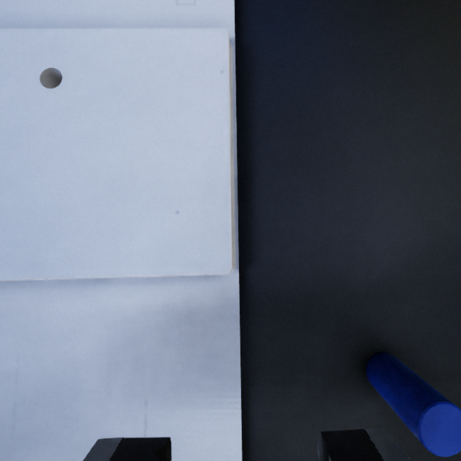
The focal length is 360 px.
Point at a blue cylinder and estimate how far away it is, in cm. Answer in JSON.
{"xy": [452, 427], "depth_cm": 11.2}
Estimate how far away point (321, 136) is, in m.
0.173
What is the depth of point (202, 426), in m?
0.150
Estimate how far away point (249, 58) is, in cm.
17.6
